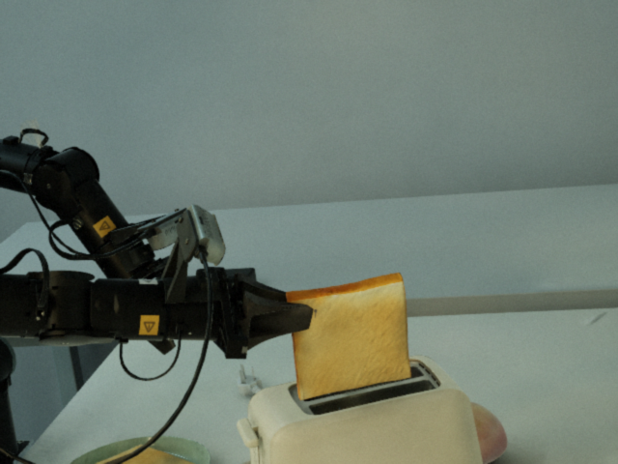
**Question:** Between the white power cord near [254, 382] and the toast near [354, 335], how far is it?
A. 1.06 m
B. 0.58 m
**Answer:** B.

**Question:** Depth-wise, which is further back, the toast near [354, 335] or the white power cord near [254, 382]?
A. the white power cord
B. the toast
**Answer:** A.

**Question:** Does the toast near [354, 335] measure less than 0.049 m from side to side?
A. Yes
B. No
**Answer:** B.

